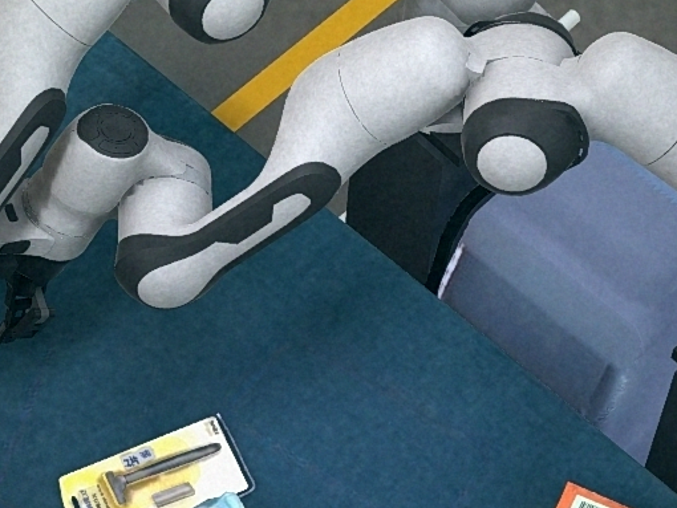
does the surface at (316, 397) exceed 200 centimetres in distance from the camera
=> Yes.
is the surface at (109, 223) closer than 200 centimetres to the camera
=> No.
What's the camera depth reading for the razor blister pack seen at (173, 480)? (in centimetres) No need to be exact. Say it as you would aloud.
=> Three hundred seventeen centimetres.
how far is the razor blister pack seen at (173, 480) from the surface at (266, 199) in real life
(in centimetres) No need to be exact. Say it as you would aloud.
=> Forty-one centimetres.
